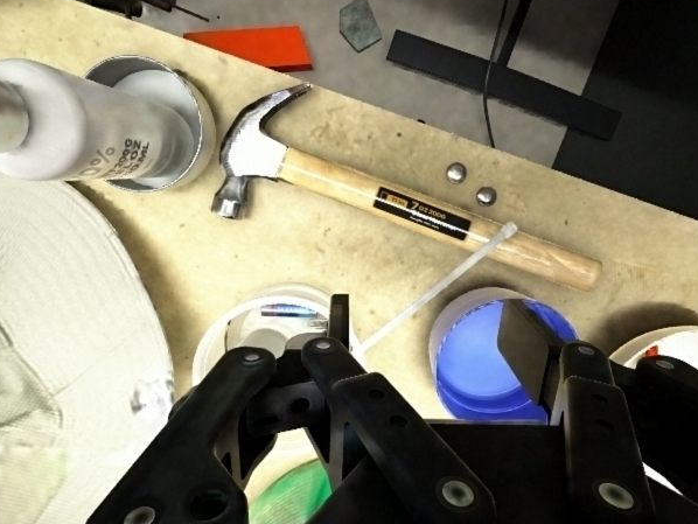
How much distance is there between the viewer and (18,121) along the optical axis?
0.165 meters

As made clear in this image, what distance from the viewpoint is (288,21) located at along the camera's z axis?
114.3 centimetres

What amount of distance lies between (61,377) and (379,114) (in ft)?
0.929

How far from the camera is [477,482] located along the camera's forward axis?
0.069 meters

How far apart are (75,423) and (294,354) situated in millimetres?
250

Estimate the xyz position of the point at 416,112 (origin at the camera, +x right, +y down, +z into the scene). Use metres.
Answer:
(0.189, -0.418, 1.197)

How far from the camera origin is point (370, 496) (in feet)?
0.243

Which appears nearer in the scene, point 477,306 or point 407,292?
point 477,306

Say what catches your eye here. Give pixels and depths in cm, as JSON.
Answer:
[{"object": "grey bottle", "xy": [125, 146], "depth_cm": 22.3}, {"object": "white zip tie", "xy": [508, 229], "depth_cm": 27.3}]

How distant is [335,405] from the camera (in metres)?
0.096

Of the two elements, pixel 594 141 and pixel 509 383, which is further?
pixel 594 141

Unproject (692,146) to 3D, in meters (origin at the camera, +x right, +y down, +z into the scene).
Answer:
(0.992, -0.333, 1.218)

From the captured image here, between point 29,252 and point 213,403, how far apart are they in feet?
0.930

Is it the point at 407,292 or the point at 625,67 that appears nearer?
the point at 407,292

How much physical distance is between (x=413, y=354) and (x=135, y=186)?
0.814 ft

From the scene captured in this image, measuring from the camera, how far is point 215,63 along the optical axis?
0.309 metres

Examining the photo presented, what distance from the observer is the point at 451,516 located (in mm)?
63

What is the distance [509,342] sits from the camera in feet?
0.508
